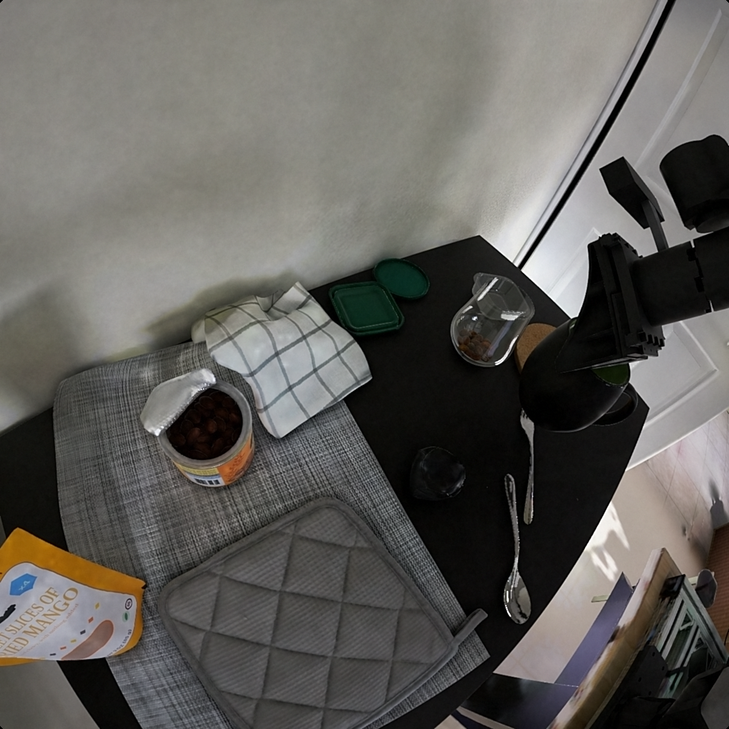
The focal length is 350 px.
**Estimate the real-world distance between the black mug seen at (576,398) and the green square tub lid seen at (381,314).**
27.4 centimeters.

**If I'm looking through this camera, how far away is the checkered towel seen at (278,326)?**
33.6 centimeters.

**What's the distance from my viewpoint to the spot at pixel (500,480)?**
37.5 centimeters.

